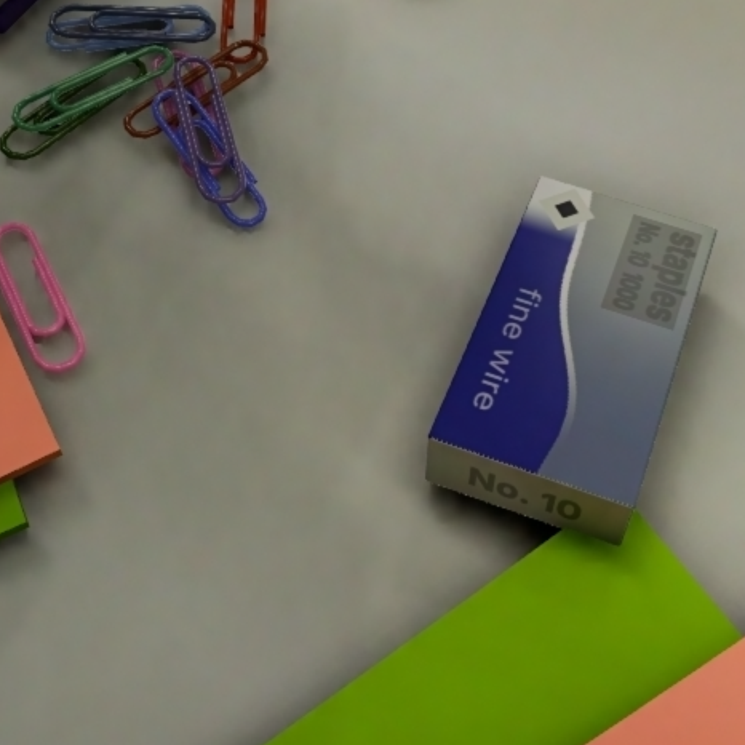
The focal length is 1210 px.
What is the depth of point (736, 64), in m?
0.225
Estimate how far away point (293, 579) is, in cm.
16.8
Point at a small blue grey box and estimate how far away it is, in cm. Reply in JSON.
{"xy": [582, 355], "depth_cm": 17.1}
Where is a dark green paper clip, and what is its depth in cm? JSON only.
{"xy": [77, 106], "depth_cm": 20.5}
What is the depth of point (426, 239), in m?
0.200
